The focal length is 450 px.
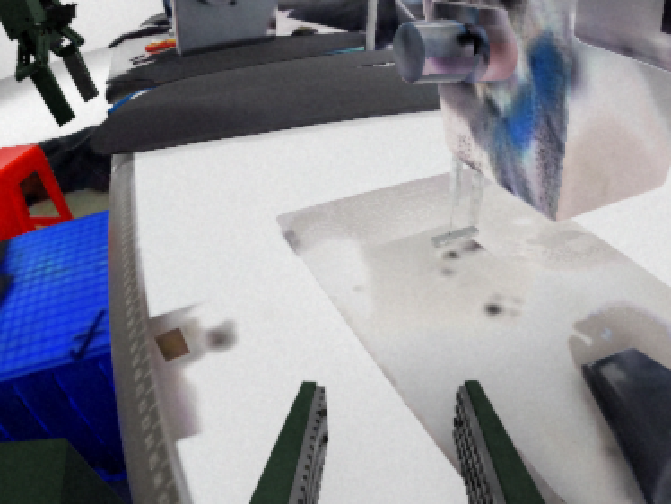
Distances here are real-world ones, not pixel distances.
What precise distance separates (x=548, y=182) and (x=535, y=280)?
0.09 m

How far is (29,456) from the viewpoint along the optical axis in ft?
1.76

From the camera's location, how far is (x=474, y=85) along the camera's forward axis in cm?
17.0

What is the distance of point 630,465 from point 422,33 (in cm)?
17.2

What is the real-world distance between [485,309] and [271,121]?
0.30 m

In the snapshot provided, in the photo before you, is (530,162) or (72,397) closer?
(530,162)

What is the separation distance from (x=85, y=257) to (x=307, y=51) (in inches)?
25.54

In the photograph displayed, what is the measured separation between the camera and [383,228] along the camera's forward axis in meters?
0.28

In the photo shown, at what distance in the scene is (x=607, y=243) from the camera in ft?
0.83

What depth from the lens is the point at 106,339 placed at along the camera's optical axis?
0.70 metres

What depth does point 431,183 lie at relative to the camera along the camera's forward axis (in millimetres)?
326

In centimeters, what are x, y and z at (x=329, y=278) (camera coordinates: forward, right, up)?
(24.0, -0.3, -1.4)

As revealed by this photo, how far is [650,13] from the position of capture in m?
0.09

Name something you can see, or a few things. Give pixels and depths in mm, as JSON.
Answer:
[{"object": "dark grey fabric panel", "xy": [270, 110], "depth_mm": 464}, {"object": "red plastic stool", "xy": [0, 174], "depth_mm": 1110}]

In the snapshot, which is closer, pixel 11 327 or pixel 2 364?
pixel 2 364

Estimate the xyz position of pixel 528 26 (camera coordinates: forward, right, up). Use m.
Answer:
(0.128, 0.063, 0.076)

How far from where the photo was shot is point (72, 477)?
0.54m
